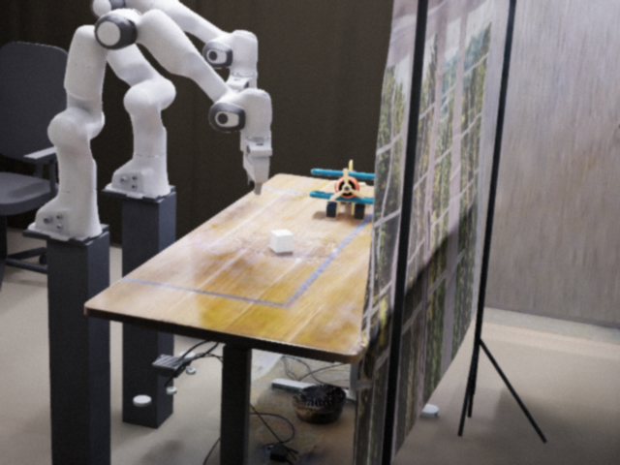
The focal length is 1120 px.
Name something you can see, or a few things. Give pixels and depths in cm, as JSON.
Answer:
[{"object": "small white cube", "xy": [283, 236], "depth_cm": 335.4}]

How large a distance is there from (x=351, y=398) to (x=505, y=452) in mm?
636

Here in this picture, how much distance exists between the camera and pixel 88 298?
11.193 ft

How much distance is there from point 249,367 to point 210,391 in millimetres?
1600

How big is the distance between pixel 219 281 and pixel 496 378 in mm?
1899

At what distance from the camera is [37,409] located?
4183 mm

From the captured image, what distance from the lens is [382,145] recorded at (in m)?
2.642

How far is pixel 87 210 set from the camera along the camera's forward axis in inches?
132.68

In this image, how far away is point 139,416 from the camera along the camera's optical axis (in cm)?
408.7

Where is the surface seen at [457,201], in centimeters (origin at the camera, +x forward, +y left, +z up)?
(372.7, -49.2, 10.5)

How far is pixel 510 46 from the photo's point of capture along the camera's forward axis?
384.6 centimetres

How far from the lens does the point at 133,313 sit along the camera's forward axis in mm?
2867

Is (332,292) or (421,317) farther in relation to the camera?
(421,317)

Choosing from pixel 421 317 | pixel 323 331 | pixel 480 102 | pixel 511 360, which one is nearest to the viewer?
pixel 323 331

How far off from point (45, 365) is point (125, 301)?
1.745 meters

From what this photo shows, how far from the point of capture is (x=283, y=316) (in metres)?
2.899

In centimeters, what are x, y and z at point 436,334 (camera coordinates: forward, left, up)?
(364.7, -41.2, -33.3)

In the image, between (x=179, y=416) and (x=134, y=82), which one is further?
(x=179, y=416)
